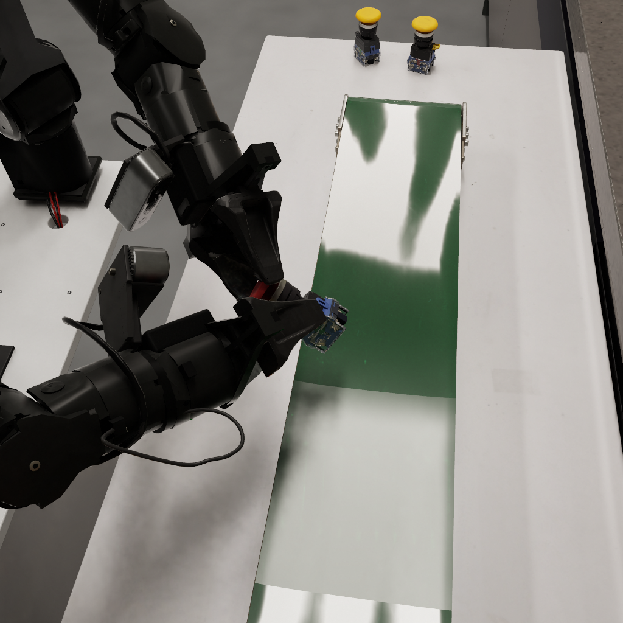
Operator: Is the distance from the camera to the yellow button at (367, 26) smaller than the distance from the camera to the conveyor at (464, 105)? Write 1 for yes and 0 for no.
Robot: 0
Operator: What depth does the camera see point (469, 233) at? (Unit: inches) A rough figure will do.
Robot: 33 in
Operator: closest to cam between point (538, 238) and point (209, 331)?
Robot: point (209, 331)
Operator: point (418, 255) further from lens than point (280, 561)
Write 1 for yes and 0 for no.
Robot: 1
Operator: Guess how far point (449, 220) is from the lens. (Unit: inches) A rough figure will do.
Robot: 29 in
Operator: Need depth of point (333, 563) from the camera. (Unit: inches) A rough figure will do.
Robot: 21 in
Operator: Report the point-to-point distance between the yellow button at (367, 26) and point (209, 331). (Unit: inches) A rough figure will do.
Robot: 27 in
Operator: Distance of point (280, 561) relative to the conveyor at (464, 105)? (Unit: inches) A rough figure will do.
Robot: 24 in
